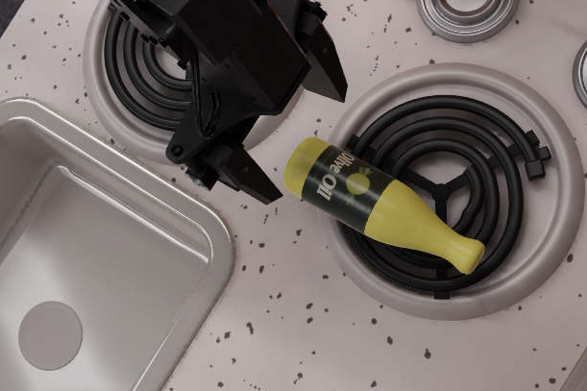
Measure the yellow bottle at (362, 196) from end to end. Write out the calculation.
Real size ~ 10.7 cm
Opposite edges: (291, 156), (478, 262)
Size in the image = sqrt((478 - 291)**2 + (262 - 156)**2) = 215 px
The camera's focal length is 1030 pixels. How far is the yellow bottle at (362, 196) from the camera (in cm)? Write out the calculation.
Depth = focal length * real size / size in the image = 1030 * 10.7 / 215 = 51.3 cm
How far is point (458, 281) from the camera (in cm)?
52.9
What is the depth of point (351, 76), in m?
0.578
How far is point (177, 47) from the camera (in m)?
0.391
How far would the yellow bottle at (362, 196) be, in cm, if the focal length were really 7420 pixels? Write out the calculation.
Depth = focal length * real size / size in the image = 7420 * 10.7 / 215 = 369.3 cm
